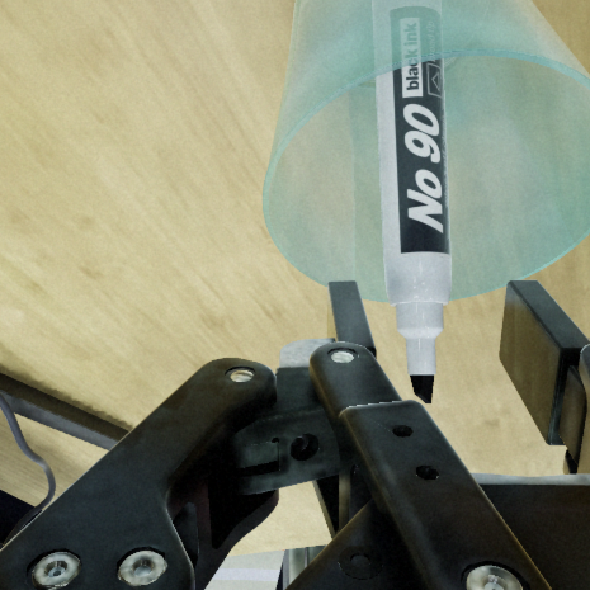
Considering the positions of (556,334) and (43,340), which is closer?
(556,334)

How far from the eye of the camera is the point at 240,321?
0.337m

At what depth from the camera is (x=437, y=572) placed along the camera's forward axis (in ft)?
0.237

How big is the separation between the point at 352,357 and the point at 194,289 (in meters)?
0.200

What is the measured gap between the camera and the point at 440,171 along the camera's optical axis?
6.72 inches

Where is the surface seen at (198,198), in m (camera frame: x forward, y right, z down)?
(0.267, -0.038, -0.038)

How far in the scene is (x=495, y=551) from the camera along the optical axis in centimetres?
7.5

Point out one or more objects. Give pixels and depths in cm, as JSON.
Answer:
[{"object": "white marker", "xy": [402, 232], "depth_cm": 16.8}]

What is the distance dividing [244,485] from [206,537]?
0.016m

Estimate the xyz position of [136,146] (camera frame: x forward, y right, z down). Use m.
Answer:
(0.244, -0.058, -0.054)

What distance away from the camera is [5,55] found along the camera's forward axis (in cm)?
21.2

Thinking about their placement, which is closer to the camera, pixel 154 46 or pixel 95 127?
pixel 154 46

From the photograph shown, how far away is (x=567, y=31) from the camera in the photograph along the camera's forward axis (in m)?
0.212

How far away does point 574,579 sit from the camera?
80mm

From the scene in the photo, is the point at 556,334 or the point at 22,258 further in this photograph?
the point at 22,258

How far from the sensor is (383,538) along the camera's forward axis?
0.086m

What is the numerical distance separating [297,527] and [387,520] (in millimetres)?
529

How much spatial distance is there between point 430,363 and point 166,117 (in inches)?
5.04
